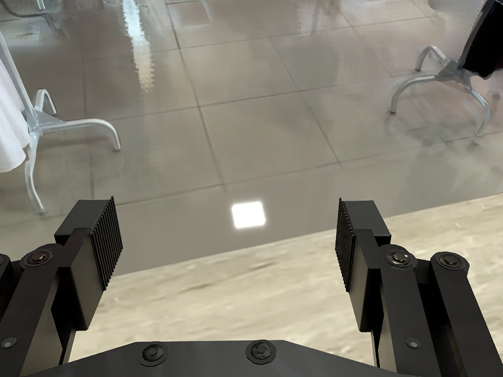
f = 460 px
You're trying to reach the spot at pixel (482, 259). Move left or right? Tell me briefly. Right, as far as I can tell.
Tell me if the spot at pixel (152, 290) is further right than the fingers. No
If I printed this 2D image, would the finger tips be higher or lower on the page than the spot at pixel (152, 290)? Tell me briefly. The finger tips are higher in the 2D image.
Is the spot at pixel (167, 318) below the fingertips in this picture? Yes.
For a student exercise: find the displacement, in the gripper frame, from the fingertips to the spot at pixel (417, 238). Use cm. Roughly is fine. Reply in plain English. Estimate: 14 cm to the right, 14 cm down and 19 cm forward.
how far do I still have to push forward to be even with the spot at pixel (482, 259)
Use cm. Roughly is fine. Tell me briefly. 18 cm or so.
